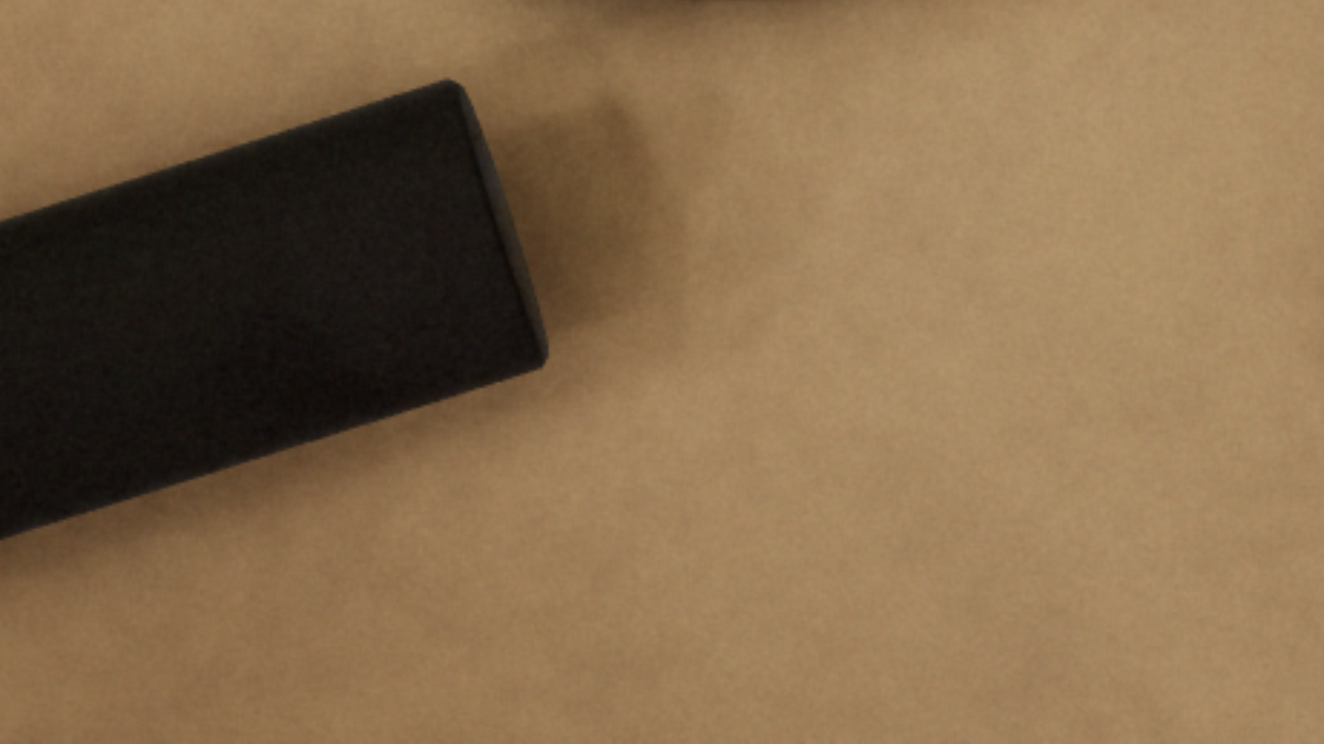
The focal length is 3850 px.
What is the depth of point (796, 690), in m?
0.314
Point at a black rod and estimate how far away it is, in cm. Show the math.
Pixel: (139, 369)
Opposite edges: (66, 201), (158, 490)
Apparent size = sqrt((158 - 66)^2 + (490 - 201)^2) = 303 px
Actual size ≈ 2.3 cm
Distance = focal length * actual size / apparent size = 3850 * 2.3 / 303 = 29.2 cm
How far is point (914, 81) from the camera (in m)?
0.327
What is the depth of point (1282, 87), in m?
0.325
